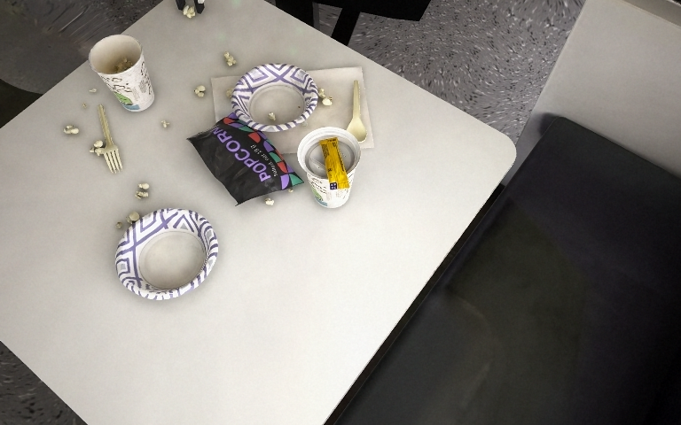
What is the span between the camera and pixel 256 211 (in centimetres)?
91.1

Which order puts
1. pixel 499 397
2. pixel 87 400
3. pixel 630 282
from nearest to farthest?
pixel 87 400 → pixel 499 397 → pixel 630 282

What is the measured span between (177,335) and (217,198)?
23.1cm

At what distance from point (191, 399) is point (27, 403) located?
0.97 m

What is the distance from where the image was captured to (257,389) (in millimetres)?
780

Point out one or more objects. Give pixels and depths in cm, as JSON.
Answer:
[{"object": "yellow packet", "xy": [336, 181], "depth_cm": 78.0}, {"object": "black popcorn bag", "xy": [228, 138], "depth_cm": 91.3}, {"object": "cream spoon", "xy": [355, 130], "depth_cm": 97.8}, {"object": "paper cup", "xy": [127, 81], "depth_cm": 92.8}, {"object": "patterned paper bowl", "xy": [160, 252], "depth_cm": 87.7}]

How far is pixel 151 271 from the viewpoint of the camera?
33.97 inches

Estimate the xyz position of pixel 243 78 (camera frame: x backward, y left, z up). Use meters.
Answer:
(-0.991, 0.172, 0.238)

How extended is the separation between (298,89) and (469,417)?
669mm

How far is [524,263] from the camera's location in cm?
114.3

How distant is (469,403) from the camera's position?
3.341 ft

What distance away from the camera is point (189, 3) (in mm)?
1135

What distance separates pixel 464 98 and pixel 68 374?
1552 mm

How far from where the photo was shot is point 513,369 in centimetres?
104.6

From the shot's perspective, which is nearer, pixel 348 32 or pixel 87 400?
pixel 87 400

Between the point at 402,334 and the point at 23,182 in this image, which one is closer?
the point at 23,182

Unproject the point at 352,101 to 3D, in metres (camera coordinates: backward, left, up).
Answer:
(-1.012, -0.022, 0.201)

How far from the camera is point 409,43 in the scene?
207.3 centimetres
